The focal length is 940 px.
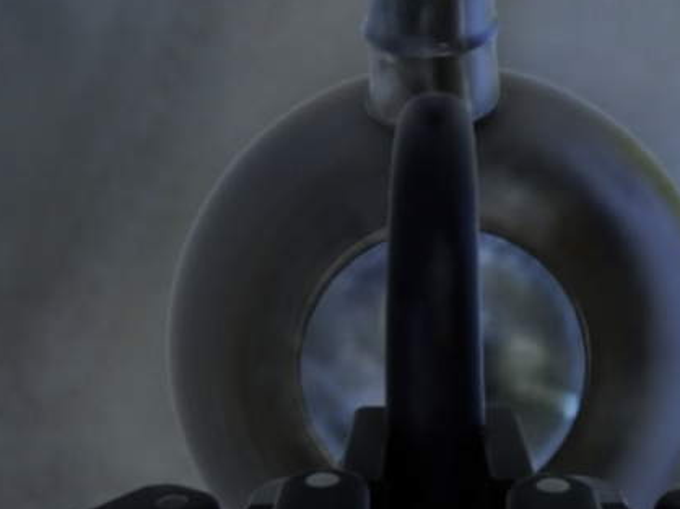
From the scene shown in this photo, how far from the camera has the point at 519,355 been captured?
241 millimetres

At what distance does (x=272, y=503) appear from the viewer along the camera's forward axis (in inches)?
5.30

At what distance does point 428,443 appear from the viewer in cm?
15.0

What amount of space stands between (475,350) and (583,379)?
10.1 centimetres

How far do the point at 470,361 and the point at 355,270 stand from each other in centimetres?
9.9

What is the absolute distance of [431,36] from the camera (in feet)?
0.81

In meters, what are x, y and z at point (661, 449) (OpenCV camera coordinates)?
(0.090, 0.055, 0.260)

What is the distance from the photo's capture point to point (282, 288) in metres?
0.26

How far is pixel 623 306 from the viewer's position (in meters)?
0.25

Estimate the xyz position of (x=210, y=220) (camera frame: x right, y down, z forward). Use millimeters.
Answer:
(-39, -10, 289)

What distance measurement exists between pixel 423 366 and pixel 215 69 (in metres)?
0.26

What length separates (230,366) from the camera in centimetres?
26.8

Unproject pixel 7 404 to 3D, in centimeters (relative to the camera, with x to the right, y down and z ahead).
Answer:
(-12.8, 5.8, 38.4)

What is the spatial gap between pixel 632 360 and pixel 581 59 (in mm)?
171

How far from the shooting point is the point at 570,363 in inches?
9.55

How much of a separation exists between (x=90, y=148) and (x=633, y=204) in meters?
0.20

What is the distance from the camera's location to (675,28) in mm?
375
